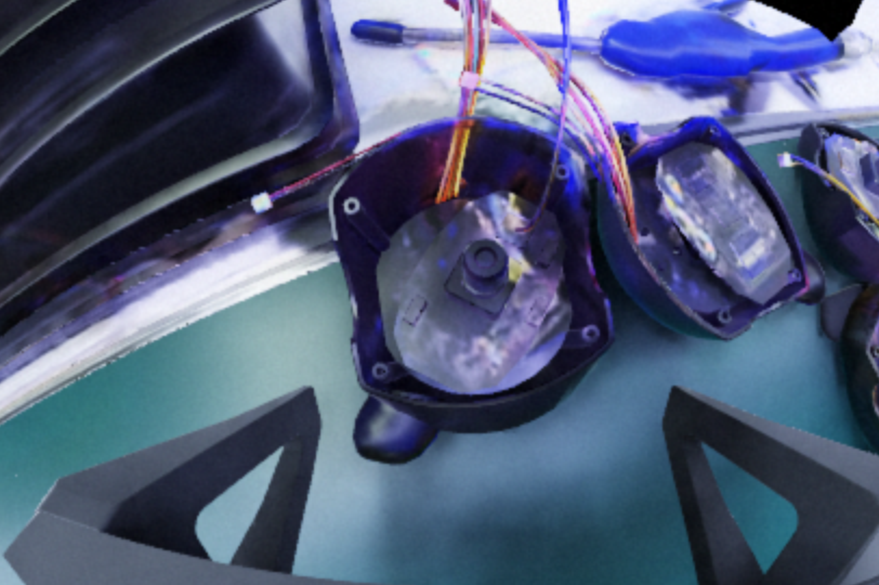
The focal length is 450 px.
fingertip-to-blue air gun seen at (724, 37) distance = 19.3cm.
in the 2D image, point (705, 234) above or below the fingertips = Above.
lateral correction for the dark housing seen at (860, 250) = Right.
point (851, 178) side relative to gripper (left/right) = Right.
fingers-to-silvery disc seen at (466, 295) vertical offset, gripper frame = Up 2.4cm.
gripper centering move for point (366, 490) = Left 4.5cm / down 4.8cm.
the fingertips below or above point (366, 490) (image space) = Above.
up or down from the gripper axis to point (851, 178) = Up.
